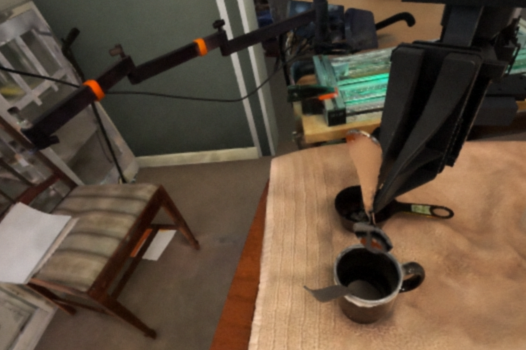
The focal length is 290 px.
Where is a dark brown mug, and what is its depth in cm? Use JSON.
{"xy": [355, 255], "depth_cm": 36.7}
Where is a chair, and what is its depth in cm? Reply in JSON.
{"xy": [76, 250], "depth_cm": 97.4}
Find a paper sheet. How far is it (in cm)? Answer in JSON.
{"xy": [22, 234], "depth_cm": 104.3}
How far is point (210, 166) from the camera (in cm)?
193.3
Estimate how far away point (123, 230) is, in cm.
101.8
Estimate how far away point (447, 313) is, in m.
0.367
